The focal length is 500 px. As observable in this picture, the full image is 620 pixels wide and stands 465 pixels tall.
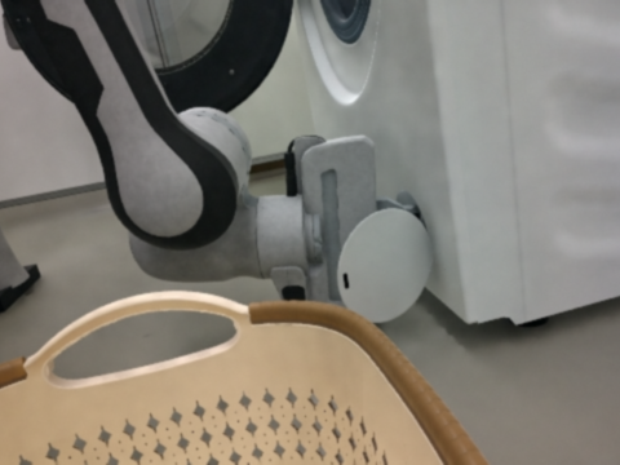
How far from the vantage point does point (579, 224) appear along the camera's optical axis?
0.44 m

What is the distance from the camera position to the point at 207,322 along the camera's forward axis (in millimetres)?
640

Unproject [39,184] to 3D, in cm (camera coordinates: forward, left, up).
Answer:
(157.0, 82.8, 14.9)

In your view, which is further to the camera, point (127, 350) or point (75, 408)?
point (127, 350)

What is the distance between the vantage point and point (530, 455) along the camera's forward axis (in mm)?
331

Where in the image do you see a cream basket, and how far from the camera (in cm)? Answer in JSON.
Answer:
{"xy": [406, 407], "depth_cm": 17.7}

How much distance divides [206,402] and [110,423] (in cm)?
5.0

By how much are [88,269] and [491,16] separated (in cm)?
86.1

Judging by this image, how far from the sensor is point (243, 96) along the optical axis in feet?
2.86

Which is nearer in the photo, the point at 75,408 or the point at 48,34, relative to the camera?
the point at 75,408

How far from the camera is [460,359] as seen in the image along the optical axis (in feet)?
1.49

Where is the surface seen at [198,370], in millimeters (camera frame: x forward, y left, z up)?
(270, 60, -74)

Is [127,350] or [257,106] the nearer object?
[127,350]

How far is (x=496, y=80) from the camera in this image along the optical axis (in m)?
0.39

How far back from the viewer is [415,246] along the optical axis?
46.6cm

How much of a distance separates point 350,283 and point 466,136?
0.521 feet

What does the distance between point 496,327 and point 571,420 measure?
0.486ft

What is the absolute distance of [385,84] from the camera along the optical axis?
1.631 ft
